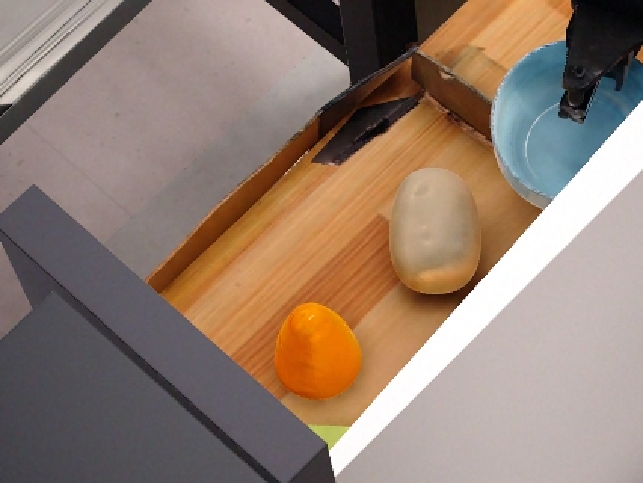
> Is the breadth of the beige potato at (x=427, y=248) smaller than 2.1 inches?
Yes.
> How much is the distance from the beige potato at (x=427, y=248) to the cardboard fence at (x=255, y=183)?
Around 3.6 inches, point to point.
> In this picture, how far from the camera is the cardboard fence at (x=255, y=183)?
40.3 inches or so.
